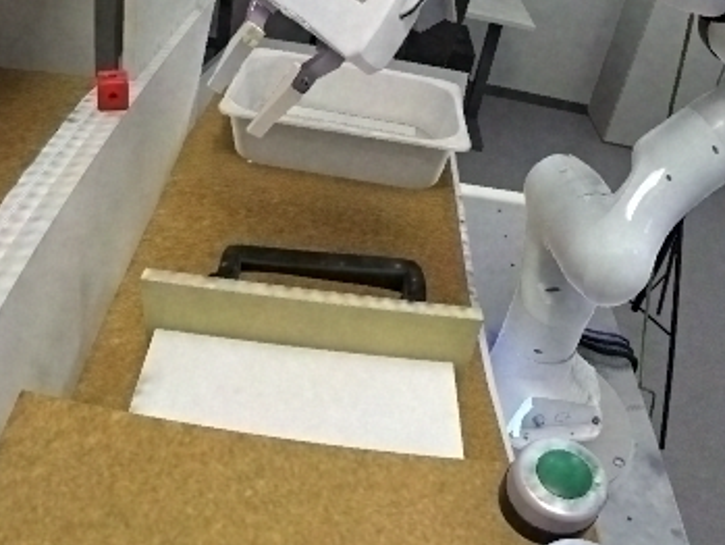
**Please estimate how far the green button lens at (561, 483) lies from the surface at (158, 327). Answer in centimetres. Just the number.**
42.9

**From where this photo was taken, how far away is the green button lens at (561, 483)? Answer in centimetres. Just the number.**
41.4

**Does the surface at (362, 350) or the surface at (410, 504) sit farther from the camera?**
surface at (362, 350)

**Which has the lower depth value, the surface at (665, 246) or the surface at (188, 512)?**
surface at (188, 512)

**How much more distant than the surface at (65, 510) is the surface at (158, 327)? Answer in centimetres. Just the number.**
29.3

